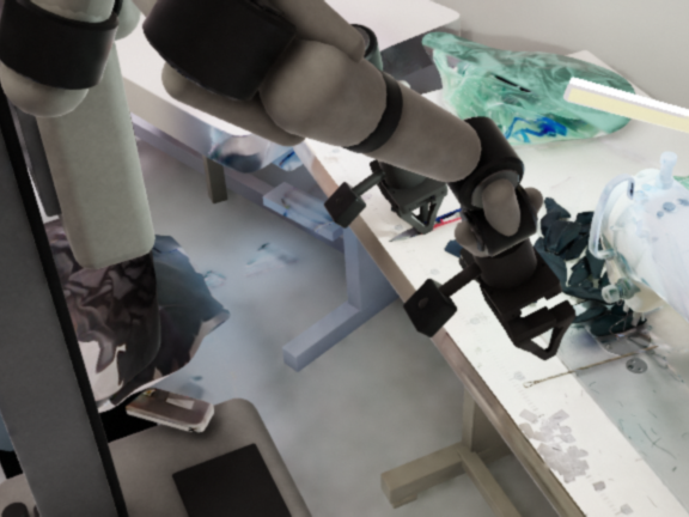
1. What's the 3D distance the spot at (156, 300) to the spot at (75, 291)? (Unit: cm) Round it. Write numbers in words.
Thirteen centimetres.
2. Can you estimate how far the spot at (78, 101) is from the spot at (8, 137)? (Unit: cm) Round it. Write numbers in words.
Eighteen centimetres.
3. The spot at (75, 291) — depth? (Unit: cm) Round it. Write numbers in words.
One hundred sixty-two centimetres.
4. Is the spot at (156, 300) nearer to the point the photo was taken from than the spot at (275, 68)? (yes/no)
No.
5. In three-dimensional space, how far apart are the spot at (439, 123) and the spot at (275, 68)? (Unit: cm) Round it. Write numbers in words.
Sixteen centimetres.
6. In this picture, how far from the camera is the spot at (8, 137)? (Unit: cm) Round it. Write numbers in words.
One hundred eight centimetres.
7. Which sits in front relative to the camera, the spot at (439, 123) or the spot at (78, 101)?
The spot at (439, 123).
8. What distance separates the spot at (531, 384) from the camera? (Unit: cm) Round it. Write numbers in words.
One hundred fourteen centimetres.
